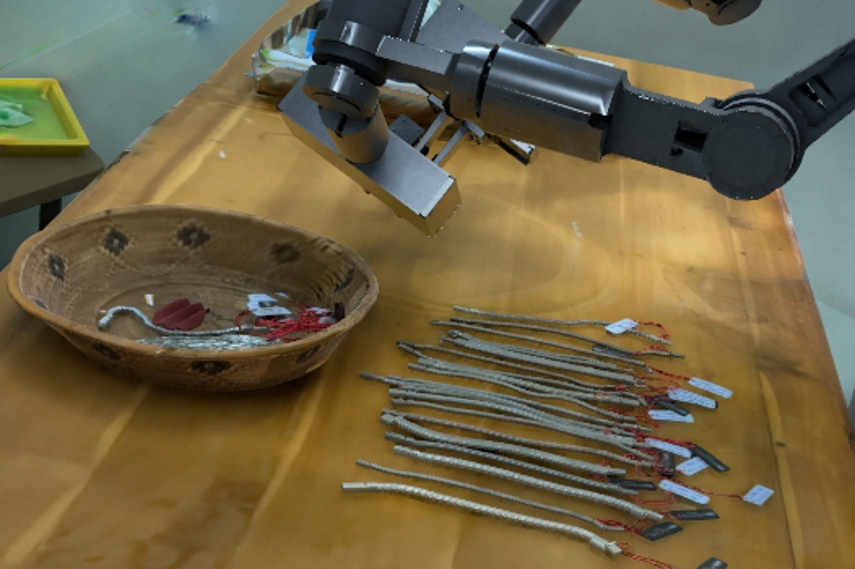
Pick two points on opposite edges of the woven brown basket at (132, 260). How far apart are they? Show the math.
True span ~ 27.8 cm
Opposite edges: (9, 266), (355, 323)
Span in pixels = sqrt((355 - 9)**2 + (323 - 266)**2) = 351 px
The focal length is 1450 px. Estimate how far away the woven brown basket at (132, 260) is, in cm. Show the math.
Depth = focal length * true span / span in pixels = 1450 * 27.8 / 351 = 114.8 cm
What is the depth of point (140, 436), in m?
1.046
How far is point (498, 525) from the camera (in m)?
1.015
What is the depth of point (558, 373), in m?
1.251
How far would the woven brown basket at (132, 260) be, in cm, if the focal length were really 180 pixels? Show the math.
Depth = focal length * true span / span in pixels = 180 * 27.8 / 351 = 14.3 cm
